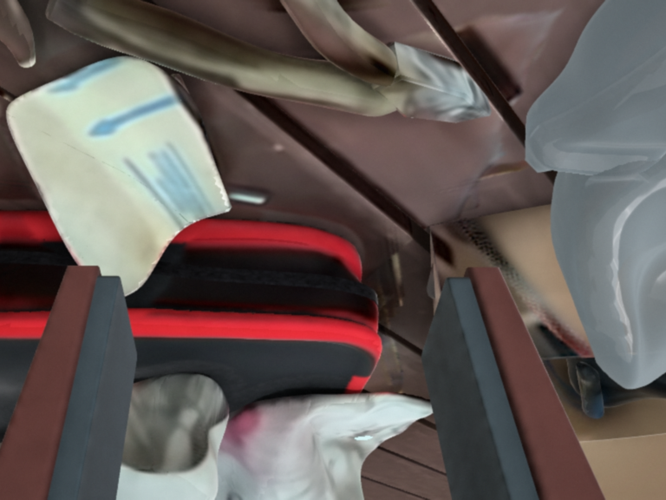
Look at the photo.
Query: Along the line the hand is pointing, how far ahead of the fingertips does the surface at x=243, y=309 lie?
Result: 12.5 cm more.
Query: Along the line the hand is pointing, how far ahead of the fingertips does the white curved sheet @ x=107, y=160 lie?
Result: 15.3 cm more.
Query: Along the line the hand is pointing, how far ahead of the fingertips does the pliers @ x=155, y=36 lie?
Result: 13.2 cm more.
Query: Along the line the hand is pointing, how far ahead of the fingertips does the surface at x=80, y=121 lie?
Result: 15.2 cm more.
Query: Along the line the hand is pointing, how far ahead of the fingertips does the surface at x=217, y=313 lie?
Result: 12.0 cm more.
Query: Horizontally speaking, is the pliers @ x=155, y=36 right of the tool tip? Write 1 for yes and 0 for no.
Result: 0
